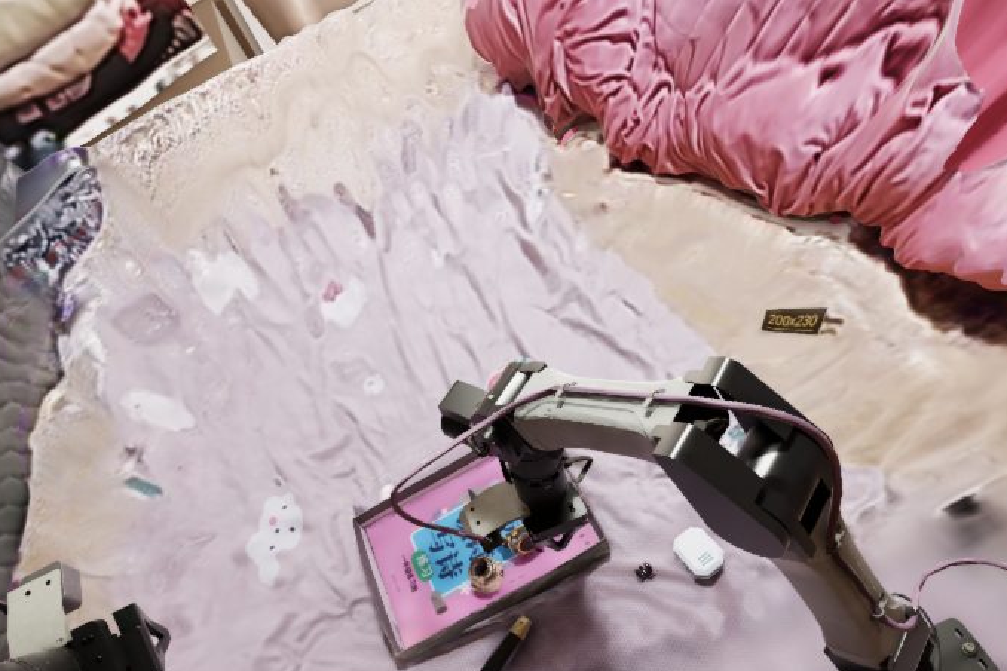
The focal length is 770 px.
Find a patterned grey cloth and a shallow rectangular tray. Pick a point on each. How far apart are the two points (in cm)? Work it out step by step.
Patterned grey cloth: pixel (46, 226), depth ≈ 177.0 cm
Shallow rectangular tray: pixel (568, 569), depth ≈ 97.8 cm
Difference across the image ≈ 130.2 cm
Depth difference = 177.0 - 97.8 = 79.2 cm
Distance = √(difference across the image² + depth difference²) = √(130.2² + 79.2²) = 152.4 cm
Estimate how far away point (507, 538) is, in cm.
100.7
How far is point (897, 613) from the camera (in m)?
0.670
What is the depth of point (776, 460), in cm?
55.2
